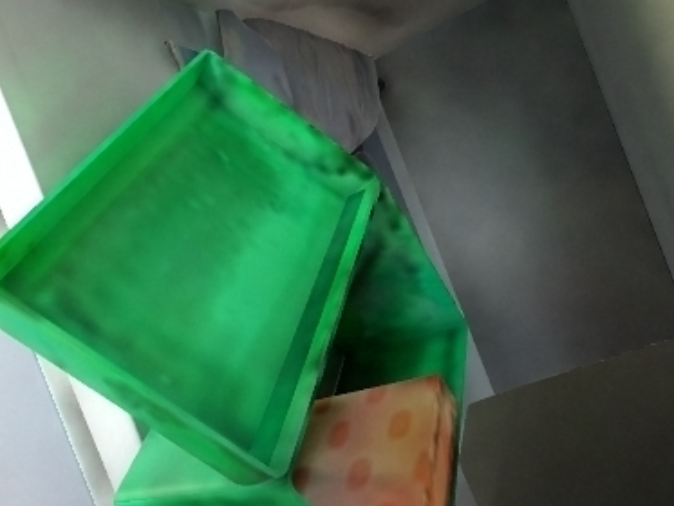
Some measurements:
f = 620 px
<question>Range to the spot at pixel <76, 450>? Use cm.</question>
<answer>Approx. 18.8 cm</answer>
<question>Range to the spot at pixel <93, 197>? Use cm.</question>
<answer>Approx. 17.0 cm</answer>
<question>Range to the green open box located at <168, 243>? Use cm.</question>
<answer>Approx. 17.7 cm</answer>
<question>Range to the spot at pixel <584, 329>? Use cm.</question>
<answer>Approx. 57.0 cm</answer>
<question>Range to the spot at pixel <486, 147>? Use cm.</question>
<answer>Approx. 57.0 cm</answer>
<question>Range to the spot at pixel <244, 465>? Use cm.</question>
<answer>Approx. 13.7 cm</answer>
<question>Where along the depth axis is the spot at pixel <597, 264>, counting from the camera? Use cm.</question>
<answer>Approx. 55.8 cm</answer>
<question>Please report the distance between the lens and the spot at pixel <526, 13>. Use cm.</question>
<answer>Approx. 54.2 cm</answer>
